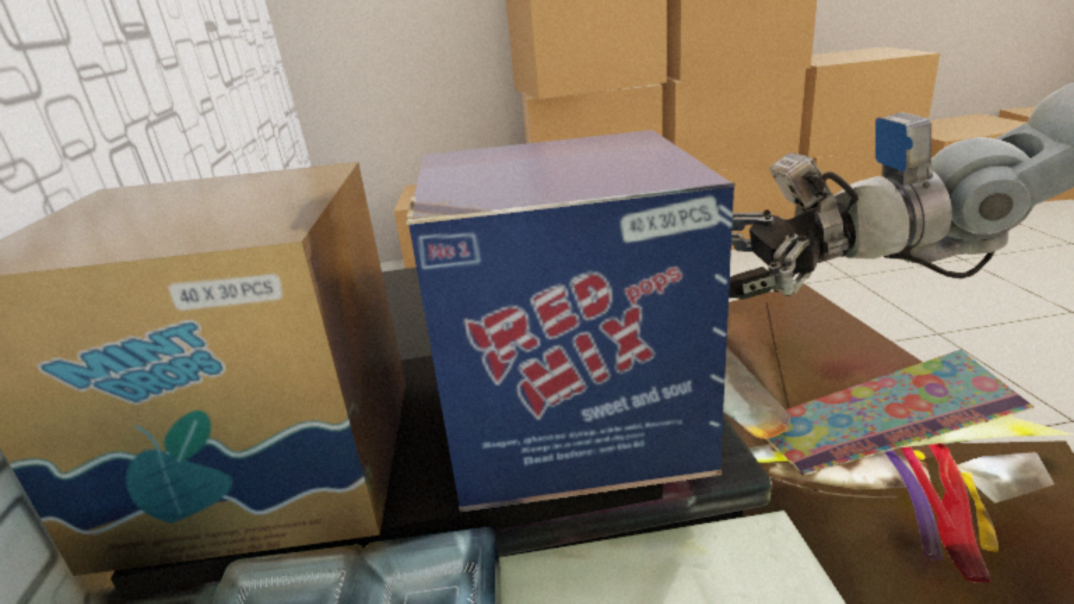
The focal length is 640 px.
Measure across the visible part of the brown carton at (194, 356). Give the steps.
Physical size ≈ 33.9 cm
Edges: (171, 181), (221, 556)
Apparent size = √((221 − 171)² + (556 − 181)²) = 378 px
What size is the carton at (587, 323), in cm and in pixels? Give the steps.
Physical size ≈ 33.1 cm
Edges: (561, 139), (611, 490)
Apparent size = √((611 − 561)² + (490 − 139)²) = 355 px
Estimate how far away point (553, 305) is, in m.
0.50
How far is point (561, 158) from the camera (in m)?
0.59
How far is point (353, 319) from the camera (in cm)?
55.2
